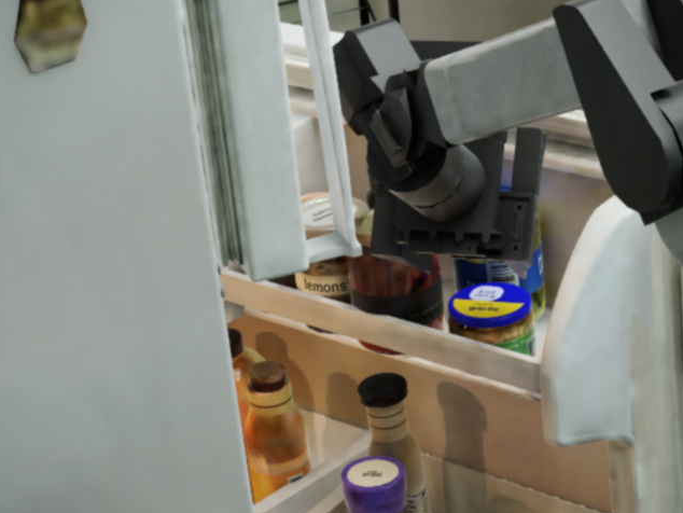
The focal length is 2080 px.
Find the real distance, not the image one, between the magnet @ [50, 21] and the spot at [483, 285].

Around 53 cm

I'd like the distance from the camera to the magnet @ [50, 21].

Around 122 cm

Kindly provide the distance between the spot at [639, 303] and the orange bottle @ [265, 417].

Around 40 cm

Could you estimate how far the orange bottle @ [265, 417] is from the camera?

Around 182 cm

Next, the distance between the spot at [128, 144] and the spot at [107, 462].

Around 22 cm

